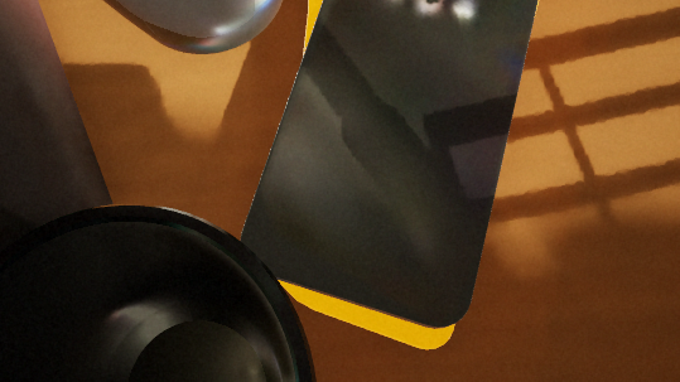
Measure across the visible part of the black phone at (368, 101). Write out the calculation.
Physical size ≈ 7.0 cm
Edges: (292, 84), (508, 133)
Apparent size = √((508 - 292)² + (133 - 84)²) = 221 px
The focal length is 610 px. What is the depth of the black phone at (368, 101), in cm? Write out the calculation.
Depth = focal length · physical size / apparent size = 610 · 7.0 / 221 = 19.3 cm
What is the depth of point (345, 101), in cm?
20.0
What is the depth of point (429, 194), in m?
0.19
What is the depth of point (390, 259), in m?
0.18
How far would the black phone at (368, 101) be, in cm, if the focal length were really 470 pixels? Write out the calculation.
Depth = focal length · physical size / apparent size = 470 · 7.0 / 221 = 14.9 cm
